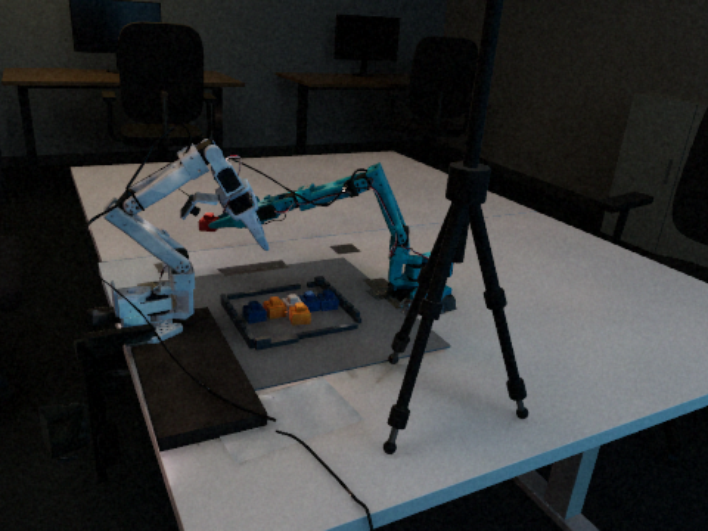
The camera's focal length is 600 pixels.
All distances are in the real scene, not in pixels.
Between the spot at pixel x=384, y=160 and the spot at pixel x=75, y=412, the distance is 157cm.
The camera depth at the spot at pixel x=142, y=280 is 114cm.
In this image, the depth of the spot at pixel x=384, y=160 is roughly 223cm.
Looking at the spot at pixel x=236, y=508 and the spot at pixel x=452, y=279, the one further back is the spot at pixel x=452, y=279.
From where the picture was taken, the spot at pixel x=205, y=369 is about 84cm away.
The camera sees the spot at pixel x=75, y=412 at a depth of 89cm.
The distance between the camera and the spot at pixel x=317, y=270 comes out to 123cm.
